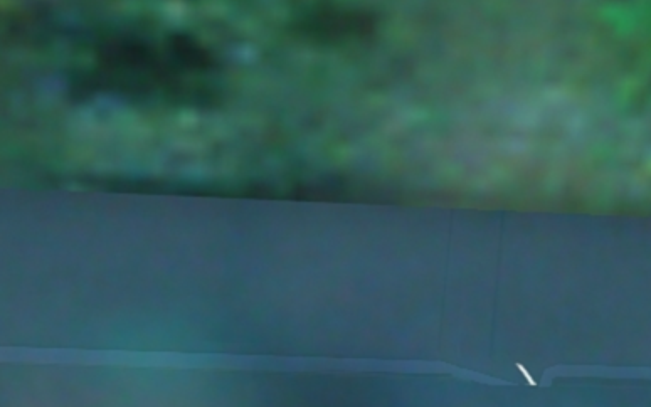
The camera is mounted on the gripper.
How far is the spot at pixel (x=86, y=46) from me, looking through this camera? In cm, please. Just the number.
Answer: 10.5
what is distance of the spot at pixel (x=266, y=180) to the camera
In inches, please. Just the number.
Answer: 4.3
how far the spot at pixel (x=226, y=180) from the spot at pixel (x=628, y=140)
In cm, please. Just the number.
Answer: 2.9
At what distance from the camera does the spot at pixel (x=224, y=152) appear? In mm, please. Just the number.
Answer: 109
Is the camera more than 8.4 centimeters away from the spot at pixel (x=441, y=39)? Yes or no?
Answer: Yes.
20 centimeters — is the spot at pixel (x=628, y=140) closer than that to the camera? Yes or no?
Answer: Yes.
